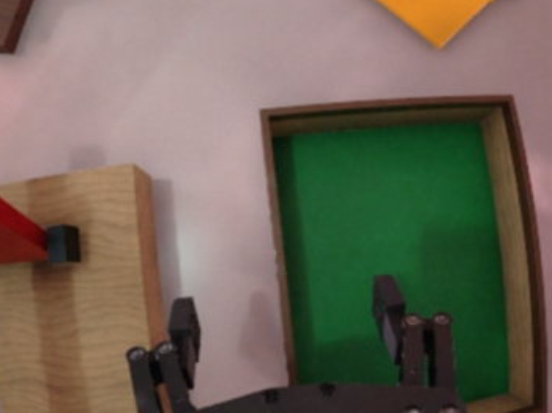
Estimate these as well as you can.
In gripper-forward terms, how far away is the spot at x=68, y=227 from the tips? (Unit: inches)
Still 1.8 inches.

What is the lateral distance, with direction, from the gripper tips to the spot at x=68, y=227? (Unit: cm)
Looks like 9.9 centimetres to the left.

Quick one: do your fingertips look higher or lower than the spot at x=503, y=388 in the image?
The fingertips are higher in the image.

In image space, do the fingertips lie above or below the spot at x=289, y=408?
In the image, the fingertips are above the spot at x=289, y=408.

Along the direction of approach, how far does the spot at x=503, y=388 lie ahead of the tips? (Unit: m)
0.012 metres along the approach axis.

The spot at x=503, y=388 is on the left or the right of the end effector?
Right for the spot at x=503, y=388.

